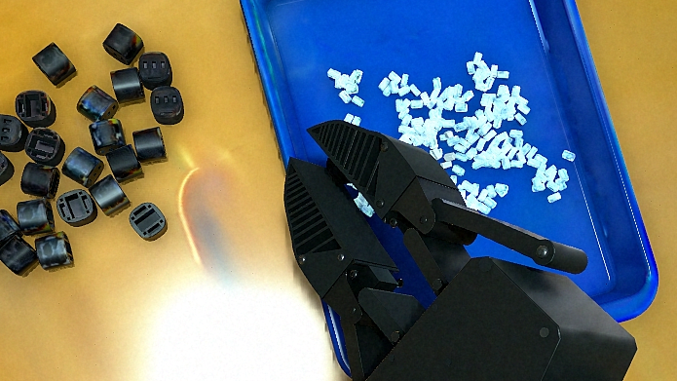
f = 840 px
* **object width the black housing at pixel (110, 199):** 13 millimetres
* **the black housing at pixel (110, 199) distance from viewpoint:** 388 millimetres
